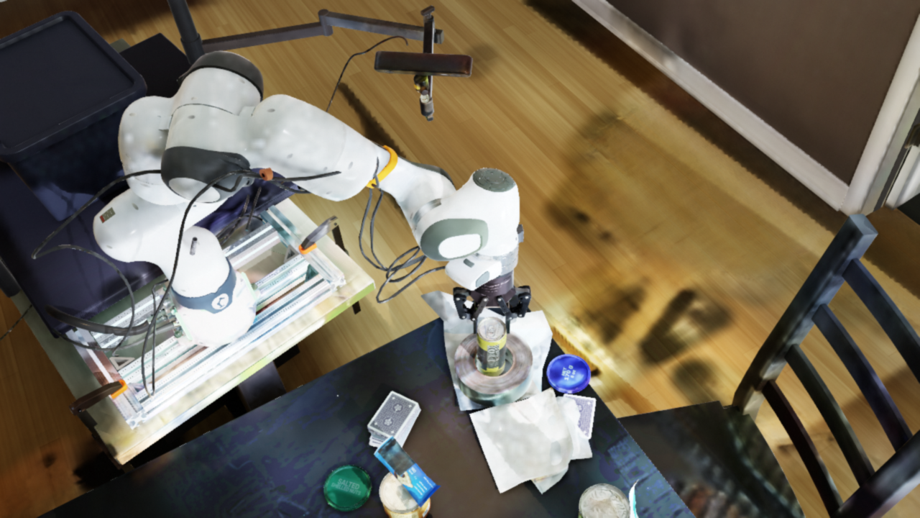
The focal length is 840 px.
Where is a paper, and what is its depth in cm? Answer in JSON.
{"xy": [509, 433], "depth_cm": 157.3}
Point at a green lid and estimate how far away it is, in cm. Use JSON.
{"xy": [350, 491], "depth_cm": 152.9}
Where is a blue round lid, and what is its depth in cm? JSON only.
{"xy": [568, 375], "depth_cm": 165.5}
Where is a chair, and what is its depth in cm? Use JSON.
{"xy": [714, 482], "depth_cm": 180.6}
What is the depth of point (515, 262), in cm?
143.0
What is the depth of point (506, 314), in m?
1.526
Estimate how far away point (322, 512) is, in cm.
151.3
